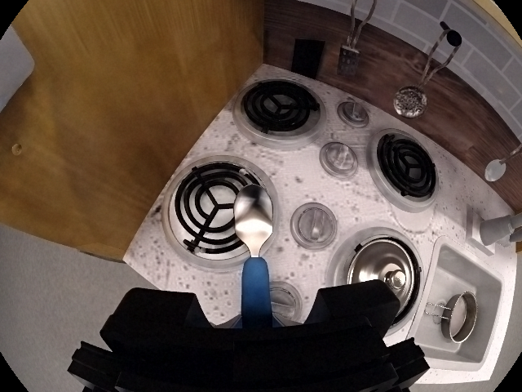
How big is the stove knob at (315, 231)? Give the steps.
True size ≈ 3.8 cm
Edge pixels: (315, 208), (315, 244)
Apparent size = 244 - 208 = 36 px
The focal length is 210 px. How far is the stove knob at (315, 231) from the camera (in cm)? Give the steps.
Depth = focal length × true size / apparent size = 210 × 3.8 / 36 = 22.2 cm
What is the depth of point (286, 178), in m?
0.24
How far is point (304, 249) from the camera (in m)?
0.21
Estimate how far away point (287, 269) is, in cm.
20.6
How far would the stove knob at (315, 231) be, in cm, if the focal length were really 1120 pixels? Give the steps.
Depth = focal length × true size / apparent size = 1120 × 3.8 / 36 = 118.2 cm
